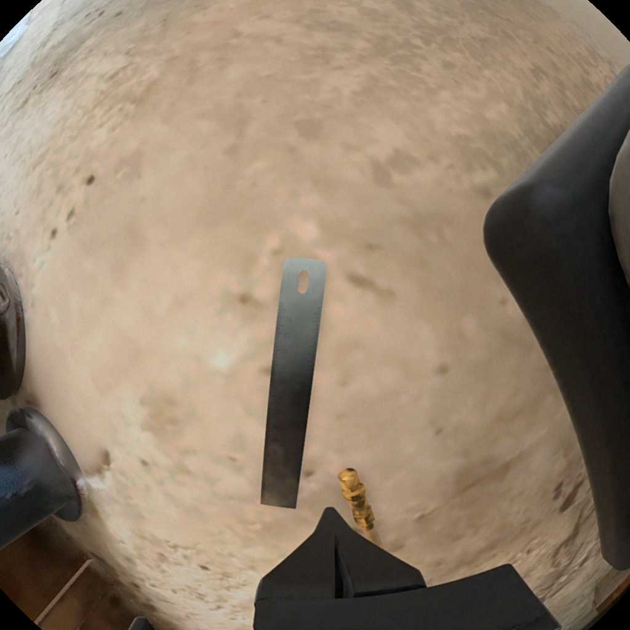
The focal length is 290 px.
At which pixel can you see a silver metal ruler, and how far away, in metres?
(290, 387), 0.185 metres

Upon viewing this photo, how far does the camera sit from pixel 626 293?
68mm

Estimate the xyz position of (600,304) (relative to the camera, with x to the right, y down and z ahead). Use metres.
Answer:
(0.114, -0.004, 0.075)

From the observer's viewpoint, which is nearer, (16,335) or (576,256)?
(576,256)

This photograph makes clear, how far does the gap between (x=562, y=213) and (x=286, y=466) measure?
0.216 meters

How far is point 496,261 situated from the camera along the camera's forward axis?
0.116 m

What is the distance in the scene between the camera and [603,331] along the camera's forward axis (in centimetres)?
7.7

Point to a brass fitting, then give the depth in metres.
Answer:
[349,491], 0.178 metres

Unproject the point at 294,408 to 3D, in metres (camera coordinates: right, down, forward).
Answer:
(-0.014, 0.063, 0.185)

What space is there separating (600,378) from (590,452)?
0.275 ft

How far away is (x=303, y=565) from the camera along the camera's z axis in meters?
0.060

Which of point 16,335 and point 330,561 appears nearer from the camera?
point 330,561

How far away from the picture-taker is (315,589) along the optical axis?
48 mm

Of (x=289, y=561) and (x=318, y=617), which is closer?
(x=318, y=617)

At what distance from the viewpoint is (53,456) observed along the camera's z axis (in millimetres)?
175

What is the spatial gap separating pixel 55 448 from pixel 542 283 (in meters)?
0.384

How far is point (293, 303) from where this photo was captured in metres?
0.183

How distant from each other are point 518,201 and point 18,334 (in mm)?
388

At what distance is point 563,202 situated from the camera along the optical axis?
0.072 meters
